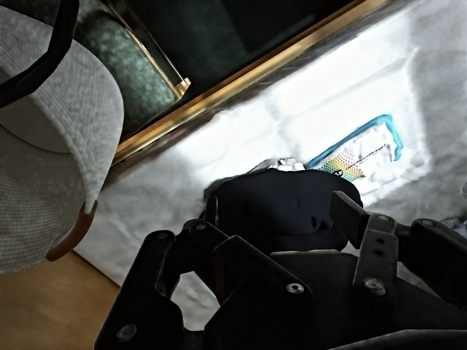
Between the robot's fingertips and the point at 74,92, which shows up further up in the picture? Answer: The point at 74,92 is further up in the picture.
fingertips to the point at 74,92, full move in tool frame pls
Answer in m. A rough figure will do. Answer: It's 0.25 m left, 0.08 m up and 0.18 m forward.
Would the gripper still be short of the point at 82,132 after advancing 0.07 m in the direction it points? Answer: Yes
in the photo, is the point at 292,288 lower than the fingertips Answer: Yes.
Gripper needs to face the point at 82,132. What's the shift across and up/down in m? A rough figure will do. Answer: Shift 0.23 m left and 0.03 m up.
